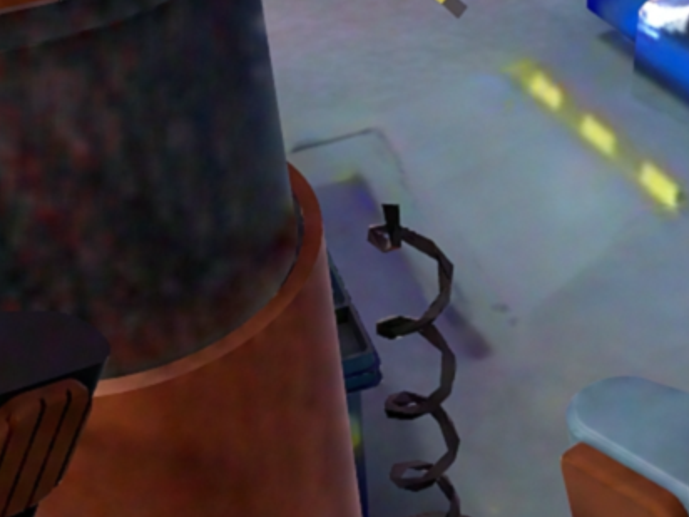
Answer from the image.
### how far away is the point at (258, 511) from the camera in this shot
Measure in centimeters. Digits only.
39.6

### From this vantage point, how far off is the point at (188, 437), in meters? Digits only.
0.355

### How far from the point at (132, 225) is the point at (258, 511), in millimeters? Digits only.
141

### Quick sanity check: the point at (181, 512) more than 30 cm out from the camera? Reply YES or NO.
YES

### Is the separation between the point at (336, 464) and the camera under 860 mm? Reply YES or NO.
YES

